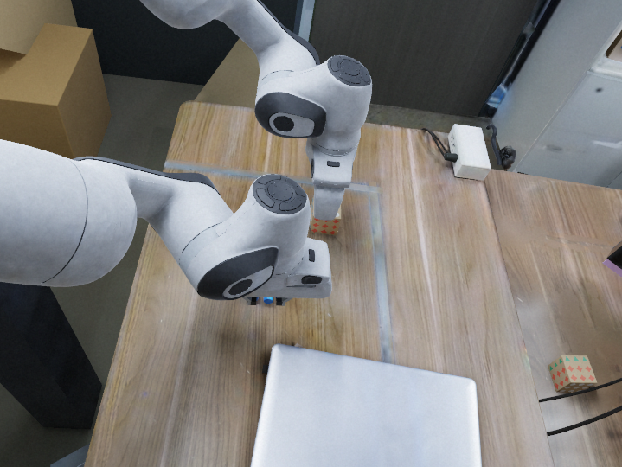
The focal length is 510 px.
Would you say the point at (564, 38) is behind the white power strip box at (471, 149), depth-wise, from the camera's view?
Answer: yes
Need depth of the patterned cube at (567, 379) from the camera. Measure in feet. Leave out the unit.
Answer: 3.3
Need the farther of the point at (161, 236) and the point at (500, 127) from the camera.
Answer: point at (500, 127)
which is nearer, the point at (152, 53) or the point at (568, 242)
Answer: point at (568, 242)
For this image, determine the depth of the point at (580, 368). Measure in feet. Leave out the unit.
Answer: 3.4
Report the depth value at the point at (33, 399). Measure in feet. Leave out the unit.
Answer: 4.5
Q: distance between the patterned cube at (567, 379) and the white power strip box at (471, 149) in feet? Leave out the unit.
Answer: 1.8
